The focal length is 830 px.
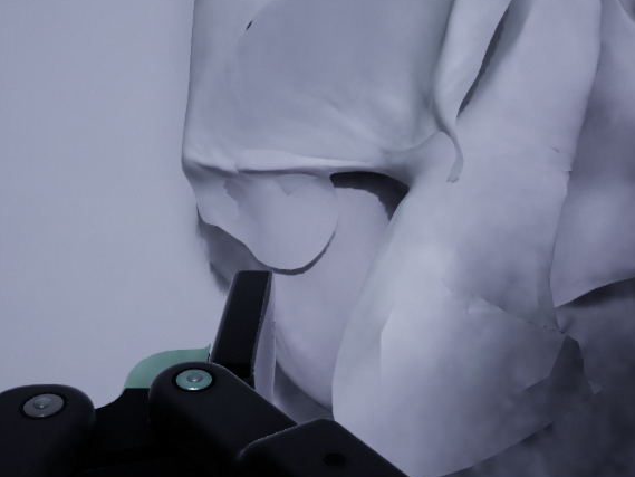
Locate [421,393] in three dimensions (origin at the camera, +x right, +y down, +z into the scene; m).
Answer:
(0.020, 0.030, 0.159)

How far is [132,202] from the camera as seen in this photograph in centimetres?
29.0

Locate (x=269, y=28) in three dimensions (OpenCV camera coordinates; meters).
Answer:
(-0.012, -0.051, 0.202)

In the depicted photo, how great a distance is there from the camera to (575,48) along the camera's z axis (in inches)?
6.51

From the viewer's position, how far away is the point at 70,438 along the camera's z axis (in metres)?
0.101

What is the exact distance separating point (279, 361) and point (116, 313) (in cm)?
8.7

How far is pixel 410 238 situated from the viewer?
165 mm

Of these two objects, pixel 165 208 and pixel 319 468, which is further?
pixel 165 208

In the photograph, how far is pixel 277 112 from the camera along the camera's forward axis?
0.687 ft

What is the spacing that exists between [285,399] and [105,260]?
8.4 centimetres

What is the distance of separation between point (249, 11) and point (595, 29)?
0.270 feet

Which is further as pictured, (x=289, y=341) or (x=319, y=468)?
(x=289, y=341)

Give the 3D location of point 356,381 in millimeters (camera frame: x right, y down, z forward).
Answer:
(8, 28, 164)

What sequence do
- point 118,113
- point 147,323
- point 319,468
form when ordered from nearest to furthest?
1. point 319,468
2. point 118,113
3. point 147,323

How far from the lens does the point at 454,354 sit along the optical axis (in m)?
0.158

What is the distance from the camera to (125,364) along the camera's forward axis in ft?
1.030

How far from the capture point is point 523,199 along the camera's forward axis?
6.51 inches

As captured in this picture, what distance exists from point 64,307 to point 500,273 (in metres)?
0.190

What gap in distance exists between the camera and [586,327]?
21.7 centimetres

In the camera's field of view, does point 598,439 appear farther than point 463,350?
Yes

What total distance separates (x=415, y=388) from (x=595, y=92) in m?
0.078

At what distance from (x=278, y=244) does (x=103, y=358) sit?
4.88 inches

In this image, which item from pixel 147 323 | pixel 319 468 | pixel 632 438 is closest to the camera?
pixel 319 468
